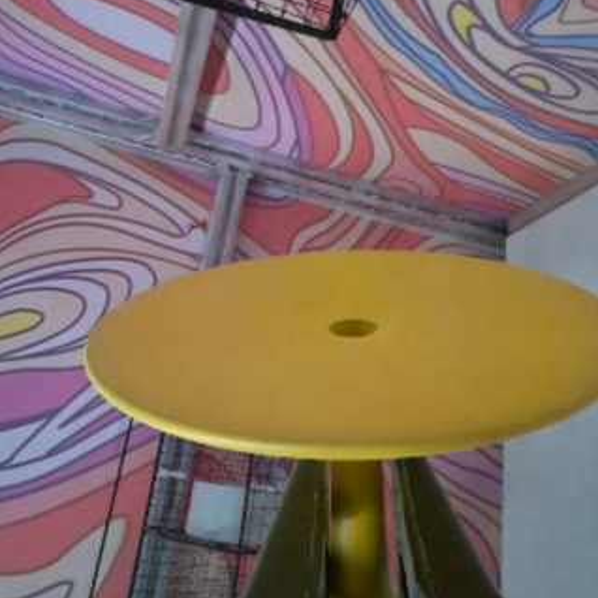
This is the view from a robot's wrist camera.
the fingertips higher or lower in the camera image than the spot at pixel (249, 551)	Higher.
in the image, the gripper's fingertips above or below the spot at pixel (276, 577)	Above.
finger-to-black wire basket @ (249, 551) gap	16.6 inches.
